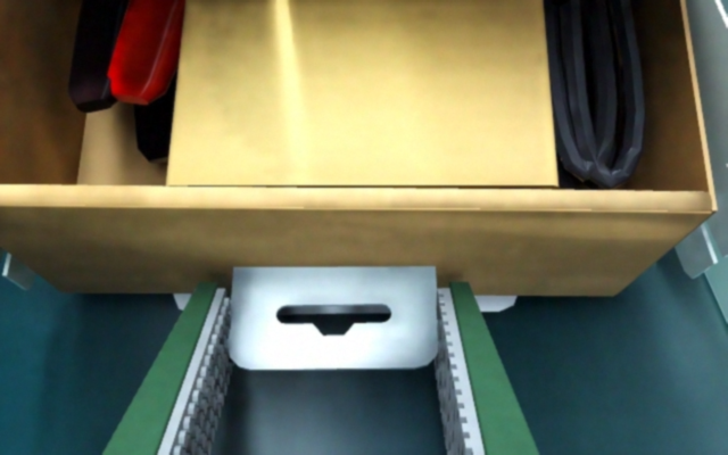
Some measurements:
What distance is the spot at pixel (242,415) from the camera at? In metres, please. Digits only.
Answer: 0.212
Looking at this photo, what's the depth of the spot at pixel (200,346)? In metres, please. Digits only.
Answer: 0.161
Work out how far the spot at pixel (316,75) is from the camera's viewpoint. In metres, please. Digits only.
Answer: 0.171
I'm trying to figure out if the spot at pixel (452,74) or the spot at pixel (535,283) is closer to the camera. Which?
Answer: spot at pixel (452,74)
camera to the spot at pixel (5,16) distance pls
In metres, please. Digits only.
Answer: 0.180
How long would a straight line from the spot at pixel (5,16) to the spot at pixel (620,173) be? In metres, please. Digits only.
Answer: 0.150
